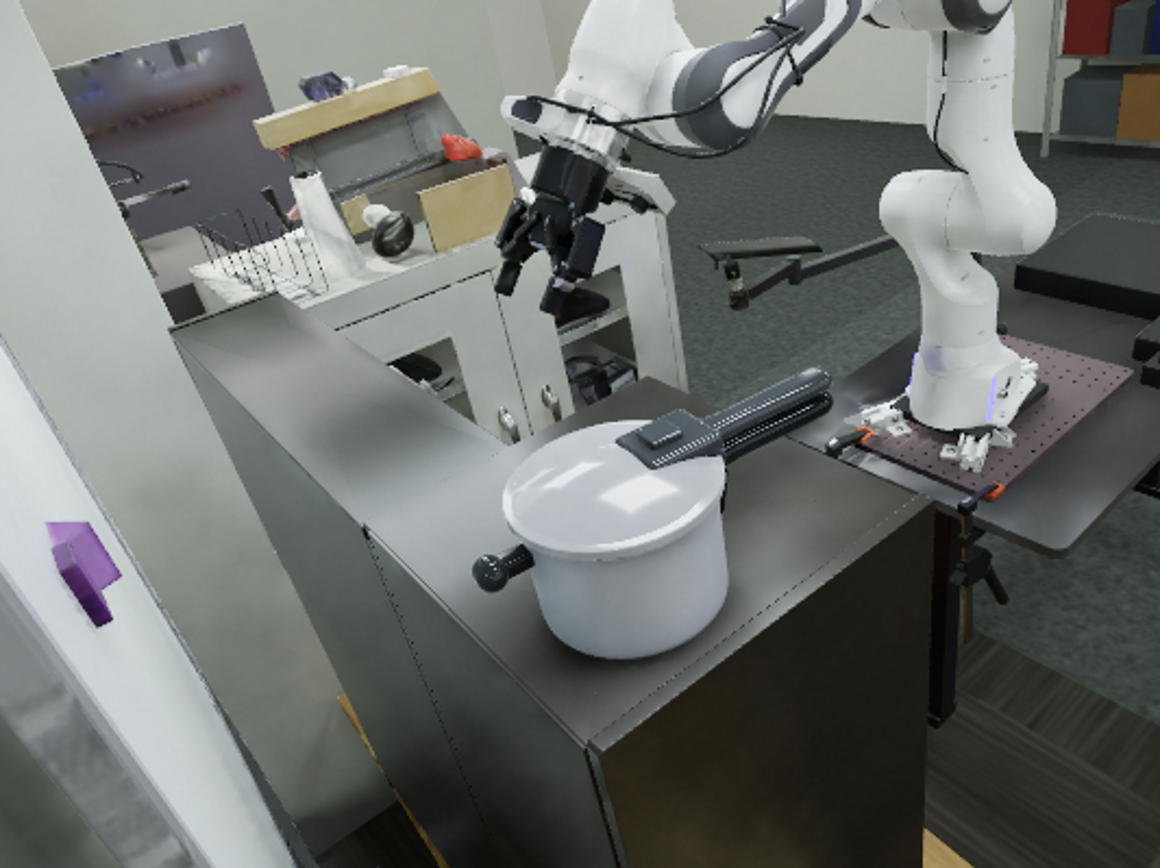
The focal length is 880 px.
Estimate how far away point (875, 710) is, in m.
0.639
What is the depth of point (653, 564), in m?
0.471
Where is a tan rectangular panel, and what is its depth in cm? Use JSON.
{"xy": [466, 218], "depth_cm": 171.6}
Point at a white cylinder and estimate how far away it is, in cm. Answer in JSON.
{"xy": [347, 257], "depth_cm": 163.7}
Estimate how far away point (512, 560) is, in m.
0.486
